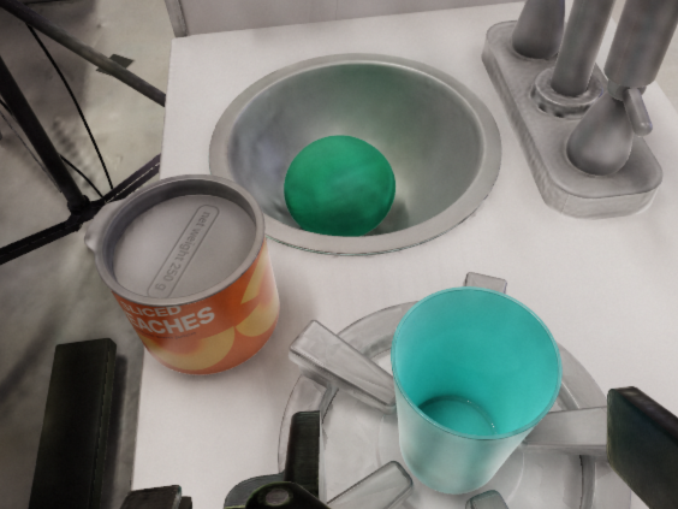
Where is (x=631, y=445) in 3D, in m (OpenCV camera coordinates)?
(0.071, 0.046, 0.144)

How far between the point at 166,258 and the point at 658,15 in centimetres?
19.7

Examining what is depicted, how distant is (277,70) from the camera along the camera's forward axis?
38.7cm

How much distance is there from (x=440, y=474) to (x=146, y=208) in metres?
0.158

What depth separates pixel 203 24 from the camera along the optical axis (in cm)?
41.6

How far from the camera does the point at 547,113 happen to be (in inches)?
13.12

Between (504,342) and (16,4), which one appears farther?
(16,4)

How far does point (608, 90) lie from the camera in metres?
0.276

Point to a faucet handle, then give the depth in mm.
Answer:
[608, 148], 290 mm

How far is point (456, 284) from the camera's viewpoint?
284 millimetres

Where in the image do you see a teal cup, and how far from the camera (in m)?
[492, 396], 0.220 m

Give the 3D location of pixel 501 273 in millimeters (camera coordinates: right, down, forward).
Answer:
(78, 9, 287)

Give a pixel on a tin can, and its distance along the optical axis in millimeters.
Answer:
(227, 343), 245 millimeters

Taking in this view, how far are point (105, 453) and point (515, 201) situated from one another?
0.570 m

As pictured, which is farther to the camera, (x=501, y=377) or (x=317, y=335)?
(x=317, y=335)

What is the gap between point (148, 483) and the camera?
0.233m

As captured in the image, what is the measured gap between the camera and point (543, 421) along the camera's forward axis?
21.6cm

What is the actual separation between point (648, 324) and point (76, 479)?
0.605 m

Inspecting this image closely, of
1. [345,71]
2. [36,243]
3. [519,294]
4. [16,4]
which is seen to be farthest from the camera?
[36,243]

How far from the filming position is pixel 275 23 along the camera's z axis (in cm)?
42.1
